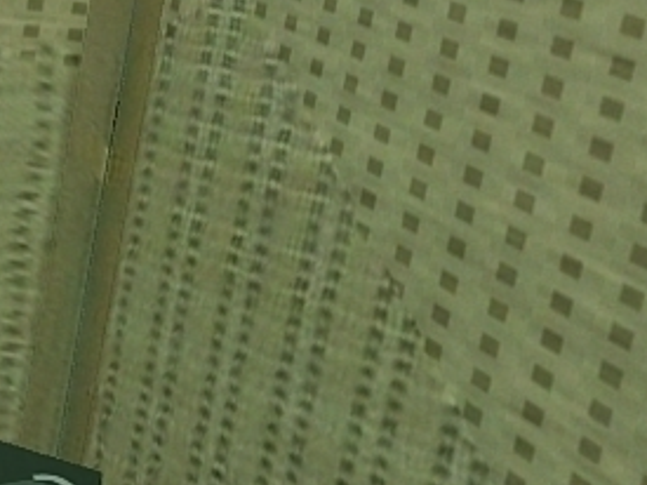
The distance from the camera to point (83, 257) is 969 mm.
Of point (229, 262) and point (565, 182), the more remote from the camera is point (229, 262).
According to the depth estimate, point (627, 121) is 604 mm from the camera.
